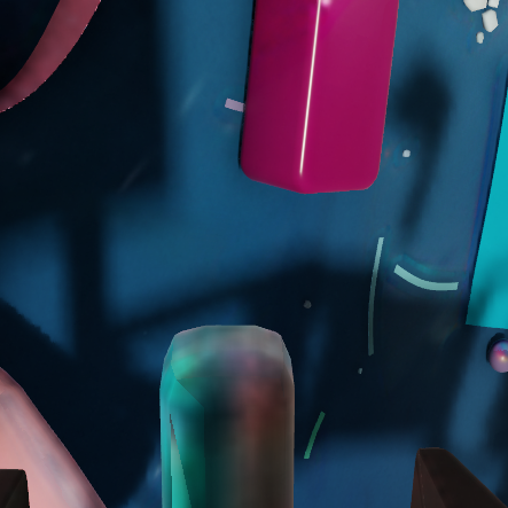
Query: Within 3 cm, is the end effector aimed at the magenta block located at (346, 9)?
Result: no
Query: How far off is the purple bead located at (498, 361) from the hand's fingertips? (Unit: cm)
Result: 41.7 cm
Query: How far is the spot at pixel (133, 360) displaced sideways from the gripper fingers? (Unit: cm)
Result: left 3.3 cm
Query: The spot at pixel (283, 291), relative to the gripper: left side or right side?
Result: right
